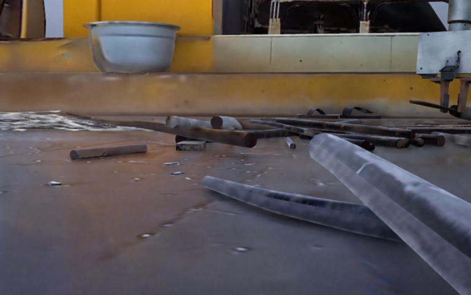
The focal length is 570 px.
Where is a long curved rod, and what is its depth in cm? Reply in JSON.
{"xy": [303, 209], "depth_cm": 40.9}
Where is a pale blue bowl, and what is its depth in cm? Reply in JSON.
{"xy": [124, 40], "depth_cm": 262.4}
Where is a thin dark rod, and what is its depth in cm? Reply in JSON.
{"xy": [249, 143], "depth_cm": 99.3}
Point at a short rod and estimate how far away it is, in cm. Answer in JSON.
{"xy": [88, 153], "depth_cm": 91.7}
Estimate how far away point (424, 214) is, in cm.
25.2
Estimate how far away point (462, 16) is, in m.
1.098
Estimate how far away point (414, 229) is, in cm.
25.5
